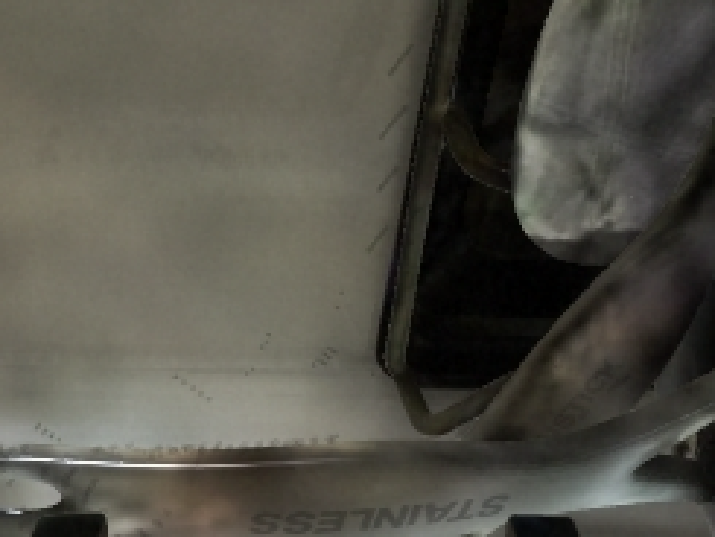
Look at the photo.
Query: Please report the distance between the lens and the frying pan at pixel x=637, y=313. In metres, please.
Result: 0.252
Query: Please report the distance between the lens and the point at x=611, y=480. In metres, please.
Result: 0.230
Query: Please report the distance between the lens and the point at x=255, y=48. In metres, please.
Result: 0.321
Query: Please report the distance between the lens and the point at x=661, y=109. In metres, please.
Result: 0.293
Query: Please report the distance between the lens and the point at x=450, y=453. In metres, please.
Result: 0.208
